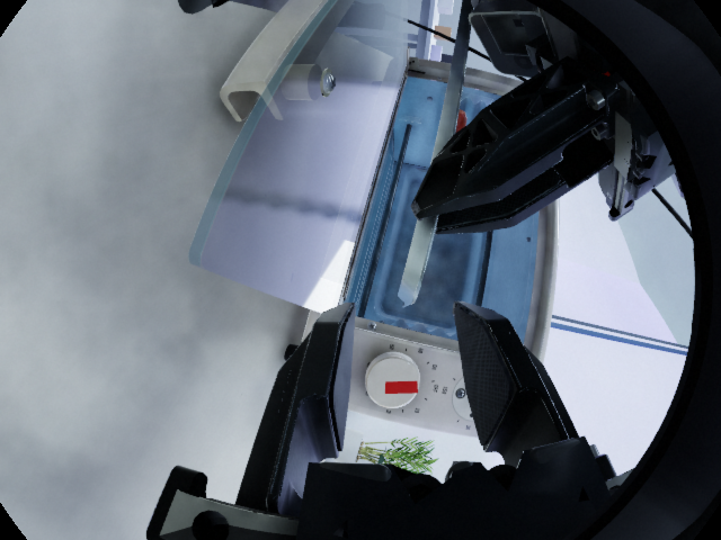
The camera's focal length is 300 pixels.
<question>Which way must you shift to be aligned with the spot at (495, 259): left or right?</question>
<answer>right</answer>
<question>How far must the end effector move forward until its tips are level with the spot at (496, 43)? Roughly is fine. Write numbers in words.</question>
<answer>five centimetres</answer>
<question>Teleop check: in the wrist view, should I jog up or down to line up with the spot at (216, 144), and how far? Roughly is fine. Write numbers in words.</question>
<answer>up six centimetres</answer>
<question>Quick one: is the spot at (216, 144) leftward of the tool tip?</question>
<answer>yes</answer>
<question>What is the remaining forward travel for the fingers to reach the spot at (495, 259)? Roughly is fine. Write numbers in words.</question>
<answer>twenty-one centimetres</answer>
